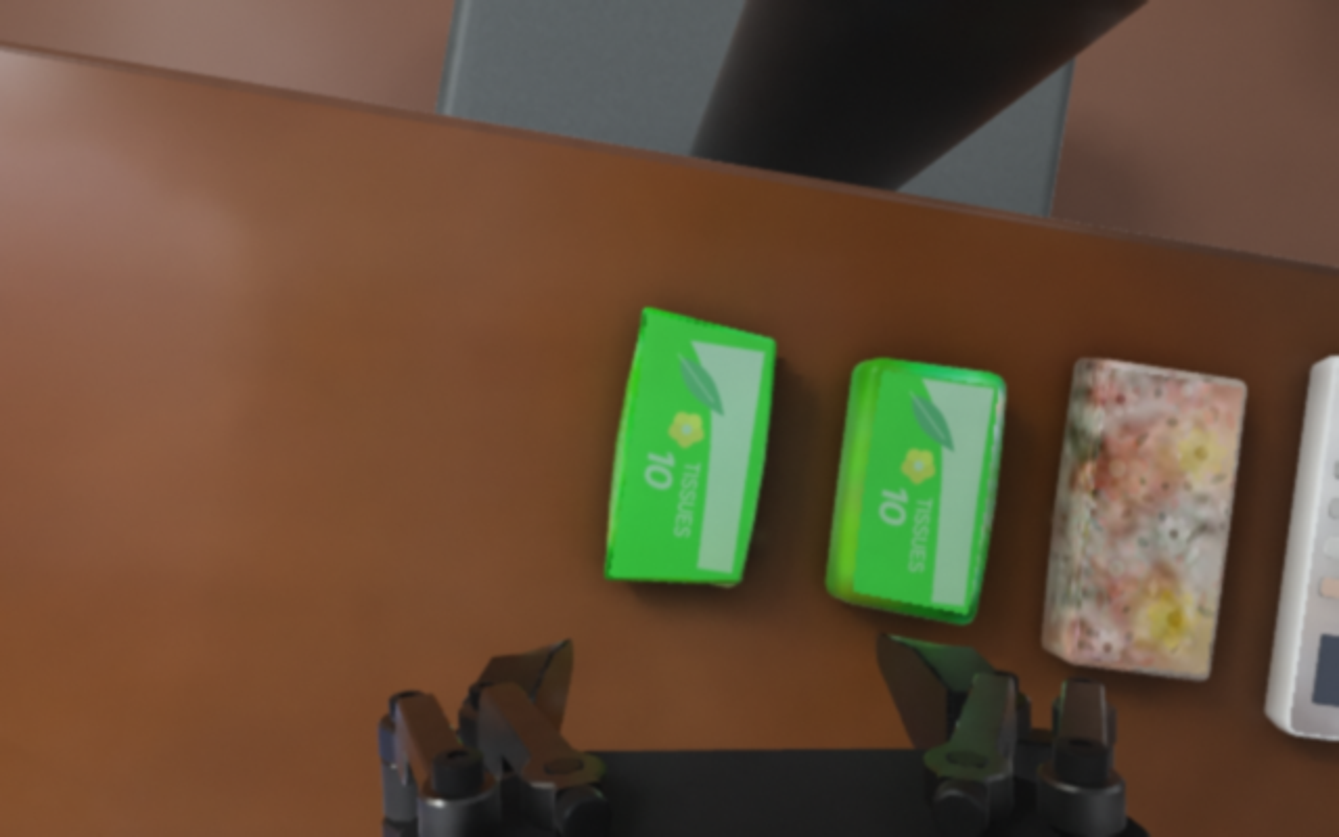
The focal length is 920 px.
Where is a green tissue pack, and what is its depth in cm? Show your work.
Location: (657, 473)
Edges: (674, 581), (706, 322)
Size in pixels = sqrt((706 - 674)^2 + (581 - 322)^2) = 261 px
Physical size: about 8.3 cm
Distance from the camera = focal length * physical size / size in pixels = 920 * 8.3 / 261 = 29.3 cm
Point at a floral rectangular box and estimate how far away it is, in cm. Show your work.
Location: (1132, 455)
Edges: (1121, 671), (1161, 368)
Size in pixels = sqrt((1161 - 1121)^2 + (671 - 368)^2) = 306 px
Physical size: about 10.1 cm
Distance from the camera = focal length * physical size / size in pixels = 920 * 10.1 / 306 = 30.4 cm
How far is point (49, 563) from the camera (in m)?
0.292
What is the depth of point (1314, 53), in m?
1.151
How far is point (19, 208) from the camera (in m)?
0.291
